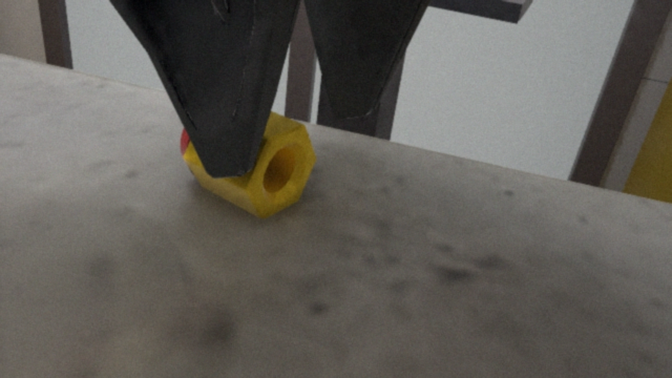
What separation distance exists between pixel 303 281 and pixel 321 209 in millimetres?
29

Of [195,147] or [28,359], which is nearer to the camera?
[28,359]

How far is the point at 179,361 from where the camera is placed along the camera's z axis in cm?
9.1

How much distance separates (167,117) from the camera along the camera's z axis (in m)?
0.175

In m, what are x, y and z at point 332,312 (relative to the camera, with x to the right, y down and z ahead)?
(-0.001, 0.024, 0.106)

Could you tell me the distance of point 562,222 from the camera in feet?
0.483

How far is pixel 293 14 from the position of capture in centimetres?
9.0

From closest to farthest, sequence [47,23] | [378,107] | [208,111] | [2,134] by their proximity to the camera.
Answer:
[208,111] → [2,134] → [378,107] → [47,23]

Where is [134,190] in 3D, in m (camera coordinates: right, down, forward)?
(-0.049, 0.000, 0.135)

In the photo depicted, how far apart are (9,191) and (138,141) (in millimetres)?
38

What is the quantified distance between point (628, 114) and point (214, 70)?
130.7 cm

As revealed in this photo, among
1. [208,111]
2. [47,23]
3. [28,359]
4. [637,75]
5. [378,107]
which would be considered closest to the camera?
[28,359]

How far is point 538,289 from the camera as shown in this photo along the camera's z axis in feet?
0.394

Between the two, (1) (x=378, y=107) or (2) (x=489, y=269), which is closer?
(2) (x=489, y=269)

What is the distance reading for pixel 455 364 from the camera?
0.098 m

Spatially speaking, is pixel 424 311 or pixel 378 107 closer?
pixel 424 311

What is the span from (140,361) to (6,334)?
23 millimetres

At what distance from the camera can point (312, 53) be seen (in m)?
1.332

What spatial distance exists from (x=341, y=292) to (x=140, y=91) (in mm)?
119

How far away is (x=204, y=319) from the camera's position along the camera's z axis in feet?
0.329

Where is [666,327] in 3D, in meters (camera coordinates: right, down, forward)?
(0.068, 0.029, 0.114)

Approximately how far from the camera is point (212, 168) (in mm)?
116

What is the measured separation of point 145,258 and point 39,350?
1.09 inches
